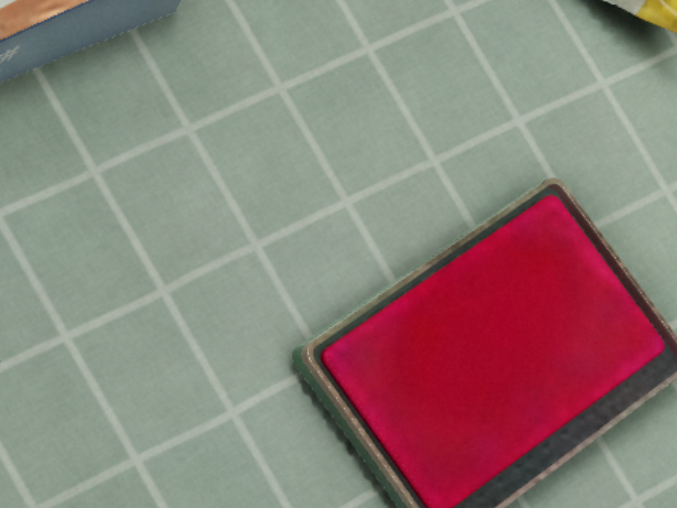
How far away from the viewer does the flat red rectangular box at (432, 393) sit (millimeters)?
The depth is 922 millimetres.

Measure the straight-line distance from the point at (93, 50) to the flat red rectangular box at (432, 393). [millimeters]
Estimated: 165 millimetres.

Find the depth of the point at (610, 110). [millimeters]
It's about 999 millimetres away.

